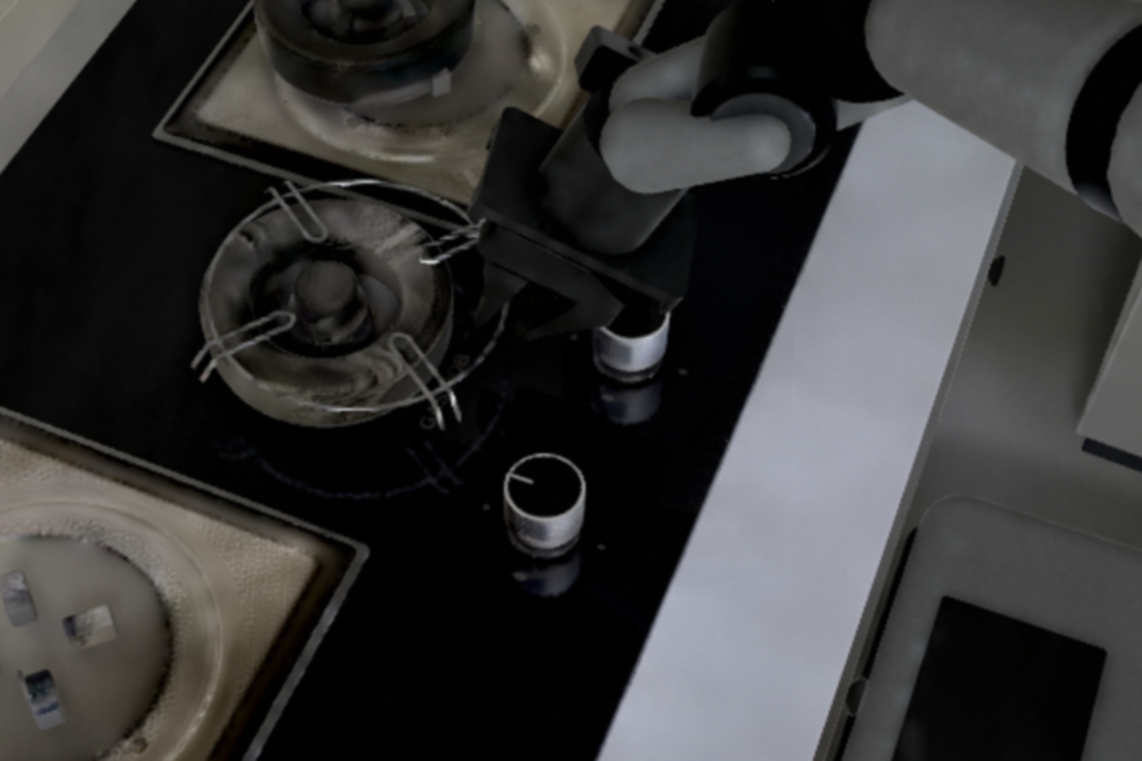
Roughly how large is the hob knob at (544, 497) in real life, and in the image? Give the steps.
Physical size ≈ 4.5 cm
Opposite edges: (544, 453), (544, 552)
Apparent size = 552 − 453 = 99 px
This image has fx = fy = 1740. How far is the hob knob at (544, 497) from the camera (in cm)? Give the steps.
Depth = focal length × physical size ÷ apparent size = 1740 × 4.5 ÷ 99 = 79.1 cm
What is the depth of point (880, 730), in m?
1.532
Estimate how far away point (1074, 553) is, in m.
1.623
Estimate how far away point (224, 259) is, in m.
0.879
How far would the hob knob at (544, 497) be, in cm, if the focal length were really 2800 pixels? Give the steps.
Depth = focal length × physical size ÷ apparent size = 2800 × 4.5 ÷ 99 = 127.3 cm
